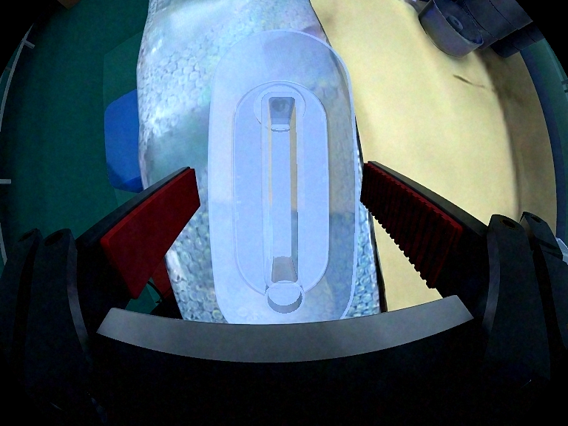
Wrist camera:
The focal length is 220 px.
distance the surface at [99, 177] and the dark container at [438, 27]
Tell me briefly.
Looks like 1.416 metres.
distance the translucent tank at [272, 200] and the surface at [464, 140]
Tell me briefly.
Looks like 0.233 metres.
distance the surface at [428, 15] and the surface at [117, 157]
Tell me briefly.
Looks like 0.718 metres.
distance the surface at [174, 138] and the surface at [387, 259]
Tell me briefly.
Looks like 0.228 metres.
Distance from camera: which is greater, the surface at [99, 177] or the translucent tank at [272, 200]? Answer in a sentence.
That would be the surface at [99, 177].
